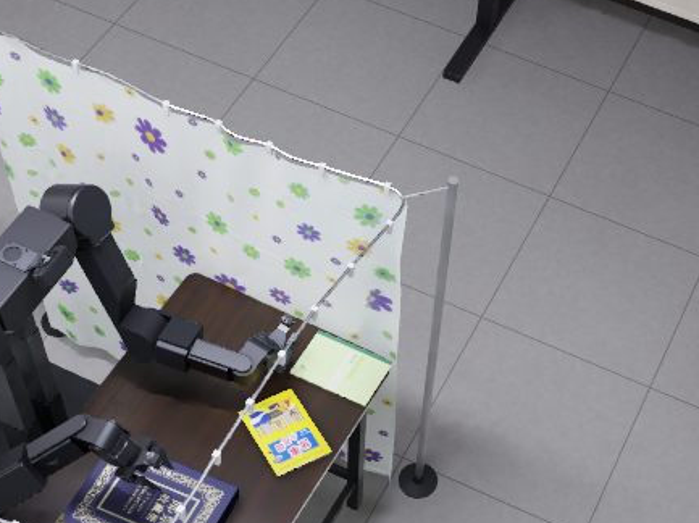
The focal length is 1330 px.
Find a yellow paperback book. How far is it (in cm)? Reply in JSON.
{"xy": [294, 447], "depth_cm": 321.4}
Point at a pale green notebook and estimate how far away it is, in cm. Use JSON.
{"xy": [334, 355], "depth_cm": 338.3}
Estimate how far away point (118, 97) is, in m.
3.093
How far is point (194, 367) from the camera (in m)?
3.169
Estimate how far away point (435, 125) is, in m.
4.898
